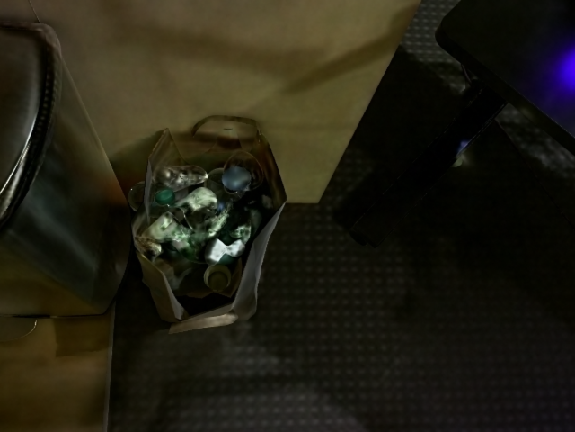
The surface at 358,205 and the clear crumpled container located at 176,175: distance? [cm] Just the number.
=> 51.2
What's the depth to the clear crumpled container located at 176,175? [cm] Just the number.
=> 99.2
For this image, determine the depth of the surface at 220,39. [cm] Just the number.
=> 71.1
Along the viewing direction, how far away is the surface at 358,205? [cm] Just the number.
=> 134.2
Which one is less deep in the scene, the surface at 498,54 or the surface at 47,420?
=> surface at 498,54
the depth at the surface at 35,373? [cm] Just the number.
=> 114.1
